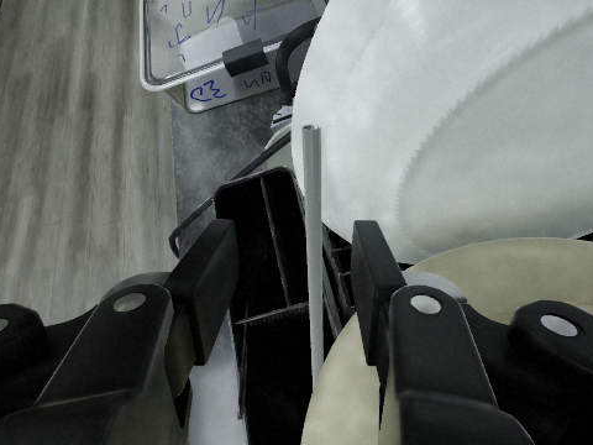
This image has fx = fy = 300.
### Which is at less depth: the thin grey straw at (309,145) or pixel (494,80)?
Pixel (494,80).

### What's the depth to pixel (509,145)?
Approximately 0.114 meters.

### Next, the distance between pixel (206,173) and the thin grey straw at (309,145).
Approximately 0.327 meters.

### Tell me which of pixel (412,50) and pixel (298,386) is more distant from the lens.
Pixel (298,386).

### what is distance of pixel (206,173) to the camera
Approximately 0.419 meters.

### what is distance between pixel (298,386) and pixel (509,145)
Approximately 0.228 meters.

### Which is at a greater distance from the camera, pixel (278,145) or pixel (356,198)?
Pixel (278,145).

